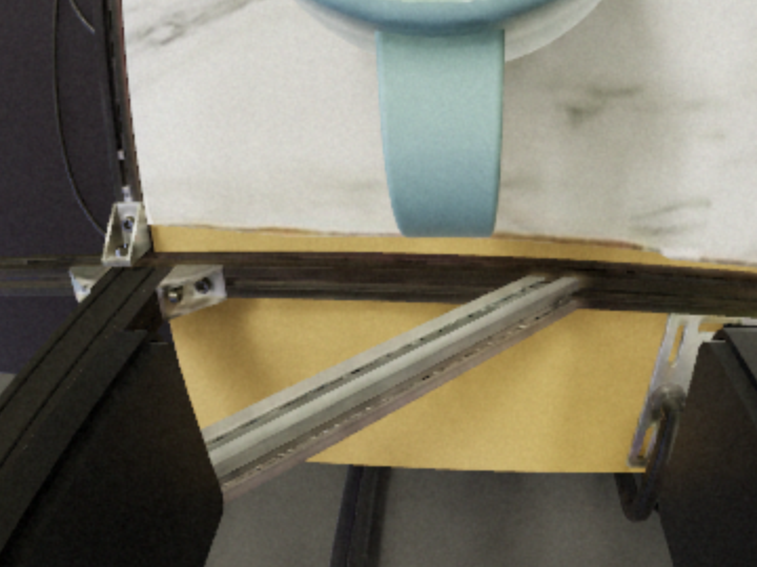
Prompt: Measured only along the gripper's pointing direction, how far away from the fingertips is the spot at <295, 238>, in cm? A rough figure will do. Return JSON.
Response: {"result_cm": 23}

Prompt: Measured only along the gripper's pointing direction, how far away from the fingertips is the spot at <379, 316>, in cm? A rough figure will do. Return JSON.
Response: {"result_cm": 23}

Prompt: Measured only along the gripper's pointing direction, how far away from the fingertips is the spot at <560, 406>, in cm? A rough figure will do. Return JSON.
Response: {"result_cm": 24}

